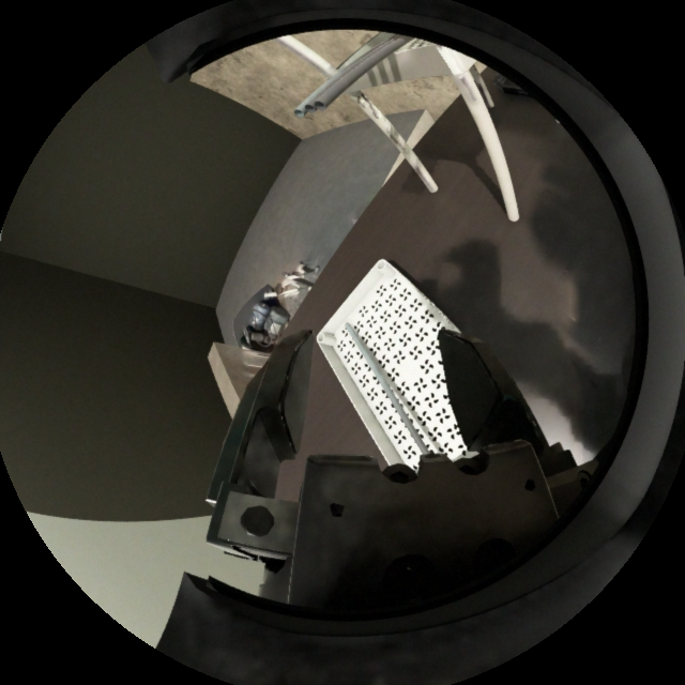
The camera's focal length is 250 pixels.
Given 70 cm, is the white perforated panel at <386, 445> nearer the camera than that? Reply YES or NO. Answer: YES
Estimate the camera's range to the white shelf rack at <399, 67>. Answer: 11.8 cm
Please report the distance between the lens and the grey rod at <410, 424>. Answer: 29.2 cm
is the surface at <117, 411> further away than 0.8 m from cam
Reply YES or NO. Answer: YES
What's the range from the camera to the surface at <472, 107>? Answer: 12.6 cm
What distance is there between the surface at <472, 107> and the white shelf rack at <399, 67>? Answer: 7.5 cm
